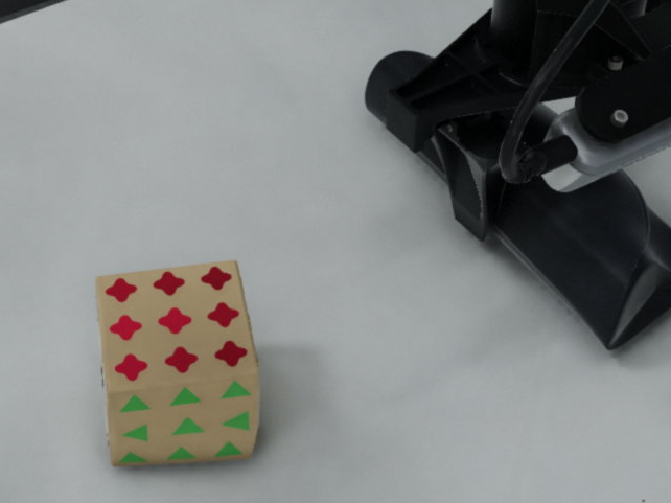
i need the depth for the tan patterned cube located at (x=168, y=367)
(in inches) No need to be exact. Answer: ~18 inches
How far from the camera would you say the spot at pixel (x=476, y=352) is? (in inches) No need to be exact. Answer: ~22 inches
Pick the nearer of the spot at pixel (x=447, y=270) and the spot at pixel (x=189, y=317). Answer: The spot at pixel (x=189, y=317)
